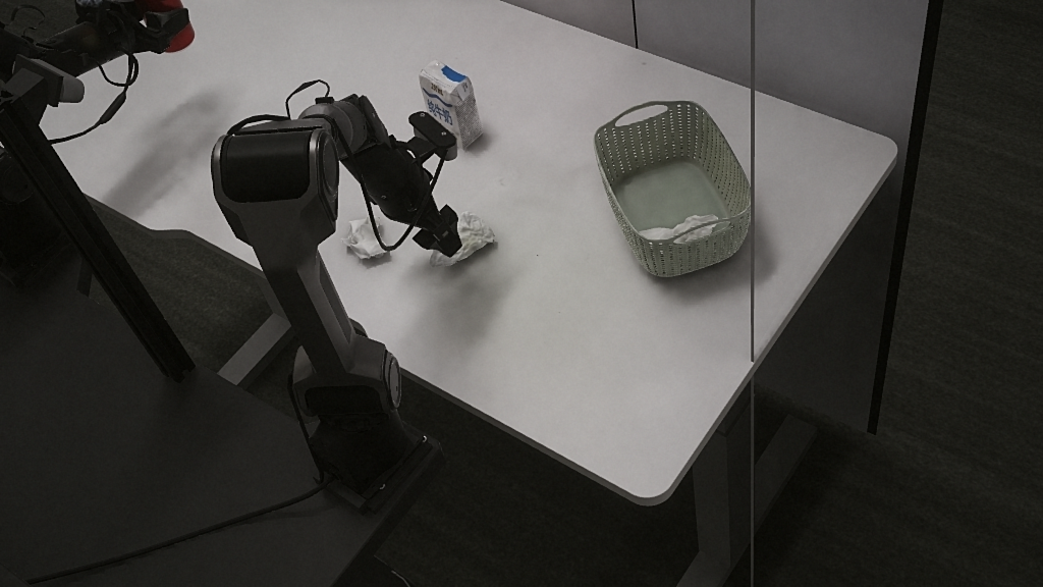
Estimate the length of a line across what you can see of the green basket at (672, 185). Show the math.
Real size ≈ 16.0 cm
Edge pixels: (613, 211), (736, 158)
Apparent size = √((736 − 613)² + (211 − 158)²) = 134 px
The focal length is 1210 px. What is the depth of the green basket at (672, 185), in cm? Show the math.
Distance = focal length × real size ÷ apparent size = 1210 × 16.0 ÷ 134 = 144.5 cm
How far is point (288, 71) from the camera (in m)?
1.791
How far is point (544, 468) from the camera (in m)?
2.182
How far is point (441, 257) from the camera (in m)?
1.489
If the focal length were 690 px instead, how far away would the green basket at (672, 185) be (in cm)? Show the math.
Distance = focal length × real size ÷ apparent size = 690 × 16.0 ÷ 134 = 82.4 cm
